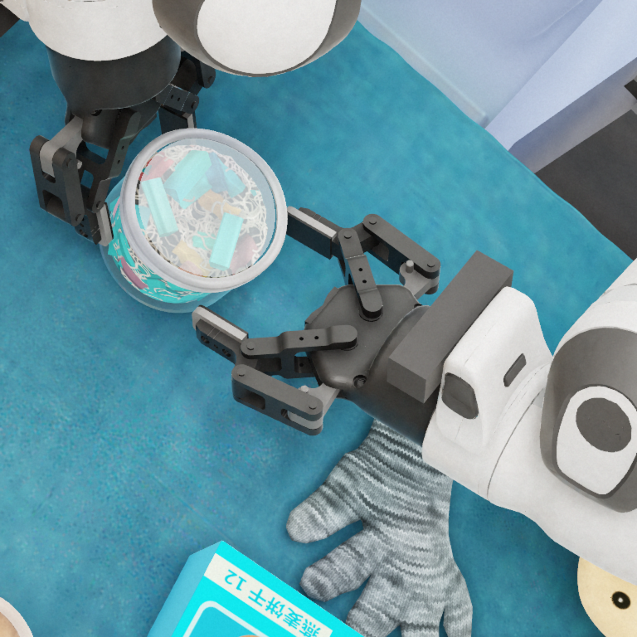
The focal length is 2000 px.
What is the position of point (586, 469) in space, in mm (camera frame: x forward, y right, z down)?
(1077, 144, 81)

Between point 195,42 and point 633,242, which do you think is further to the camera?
point 633,242

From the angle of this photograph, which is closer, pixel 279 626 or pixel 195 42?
pixel 195 42

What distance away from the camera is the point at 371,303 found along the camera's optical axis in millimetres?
1194

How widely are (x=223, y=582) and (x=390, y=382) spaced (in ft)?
0.512

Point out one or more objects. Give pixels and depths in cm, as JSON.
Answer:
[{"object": "grey glove", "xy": [396, 473], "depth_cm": 127.4}]

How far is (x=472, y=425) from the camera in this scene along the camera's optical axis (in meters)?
1.123

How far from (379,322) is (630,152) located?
36.4cm

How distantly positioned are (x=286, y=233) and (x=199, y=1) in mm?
331

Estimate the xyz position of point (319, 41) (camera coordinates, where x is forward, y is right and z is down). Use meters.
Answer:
(0.968, 0.001, -0.134)

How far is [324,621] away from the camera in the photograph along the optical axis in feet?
3.875

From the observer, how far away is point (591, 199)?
1.547 meters

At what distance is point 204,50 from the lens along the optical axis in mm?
965

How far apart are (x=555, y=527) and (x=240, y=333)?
0.220 metres

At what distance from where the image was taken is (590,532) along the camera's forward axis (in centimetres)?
111.5

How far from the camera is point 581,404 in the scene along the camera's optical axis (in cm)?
105.8

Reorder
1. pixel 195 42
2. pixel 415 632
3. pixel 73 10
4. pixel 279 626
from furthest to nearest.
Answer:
1. pixel 415 632
2. pixel 279 626
3. pixel 73 10
4. pixel 195 42

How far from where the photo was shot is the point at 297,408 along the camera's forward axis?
1.162 m
